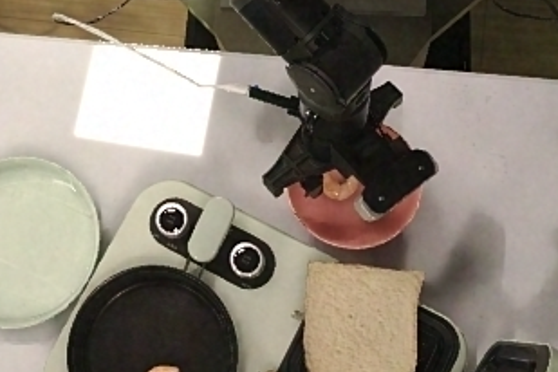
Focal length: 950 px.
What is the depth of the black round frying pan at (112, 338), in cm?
91.4
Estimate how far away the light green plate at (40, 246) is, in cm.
101.1
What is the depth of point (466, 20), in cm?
168.1
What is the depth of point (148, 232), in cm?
94.6
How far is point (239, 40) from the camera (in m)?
1.50
